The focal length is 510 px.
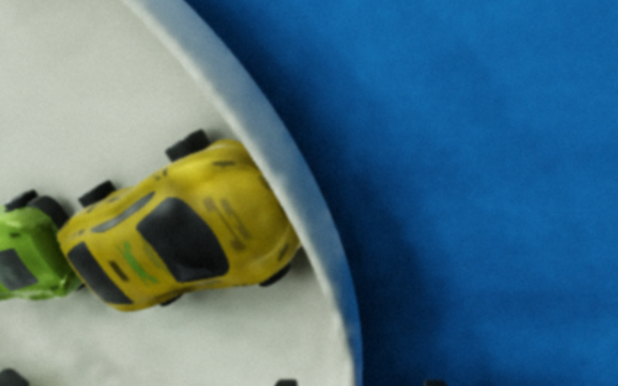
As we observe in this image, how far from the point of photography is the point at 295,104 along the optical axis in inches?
4.17

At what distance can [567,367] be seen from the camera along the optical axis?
0.11 meters

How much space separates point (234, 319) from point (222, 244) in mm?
51

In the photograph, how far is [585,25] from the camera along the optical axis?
0.07 meters

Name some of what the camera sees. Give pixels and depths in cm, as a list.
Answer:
- yellow toy car [212,193]: 10.8 cm
- green toy car [6,244]: 16.1 cm

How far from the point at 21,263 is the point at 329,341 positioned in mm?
96

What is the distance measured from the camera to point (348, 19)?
0.295 ft

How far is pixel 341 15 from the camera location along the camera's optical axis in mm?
90

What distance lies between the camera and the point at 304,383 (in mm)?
153

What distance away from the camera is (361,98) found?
0.10 meters

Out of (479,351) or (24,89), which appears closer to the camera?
(479,351)

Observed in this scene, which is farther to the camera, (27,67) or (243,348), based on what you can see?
(243,348)

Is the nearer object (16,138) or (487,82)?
(487,82)

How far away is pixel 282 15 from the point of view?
96 millimetres

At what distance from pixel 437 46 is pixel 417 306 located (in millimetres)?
63

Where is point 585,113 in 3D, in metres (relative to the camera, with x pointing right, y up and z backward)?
(0.044, 0.013, -0.078)

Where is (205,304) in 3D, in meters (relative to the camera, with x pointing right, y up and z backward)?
(-0.031, -0.034, -0.159)

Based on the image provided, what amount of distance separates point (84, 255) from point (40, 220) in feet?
0.11
